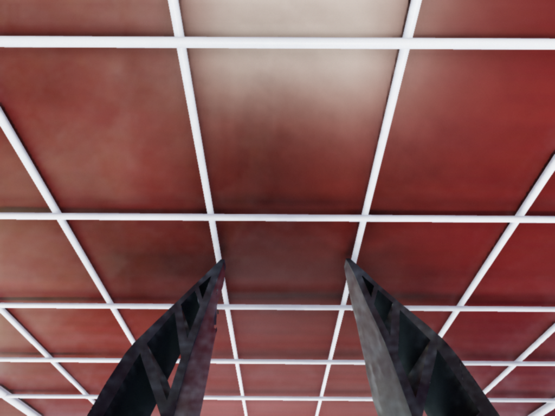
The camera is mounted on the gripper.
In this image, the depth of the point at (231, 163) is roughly 8.9 centimetres.
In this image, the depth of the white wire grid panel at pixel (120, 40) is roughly 6.5 centimetres.
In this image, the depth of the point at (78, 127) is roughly 8.2 centimetres.
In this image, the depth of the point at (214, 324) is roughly 9.9 centimetres.
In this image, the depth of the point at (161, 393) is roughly 6.8 centimetres.
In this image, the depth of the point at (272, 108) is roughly 7.9 centimetres.
